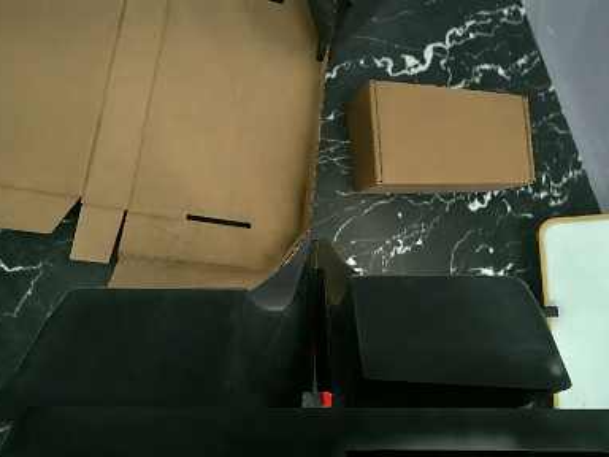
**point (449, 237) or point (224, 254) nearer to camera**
That would be point (224, 254).

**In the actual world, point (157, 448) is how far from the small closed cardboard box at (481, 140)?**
35.2 cm or so.

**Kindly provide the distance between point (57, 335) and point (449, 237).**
Straight line: 37.0 cm.

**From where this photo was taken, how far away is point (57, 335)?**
Around 3.4 cm.

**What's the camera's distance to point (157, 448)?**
2.7 cm, roughly.

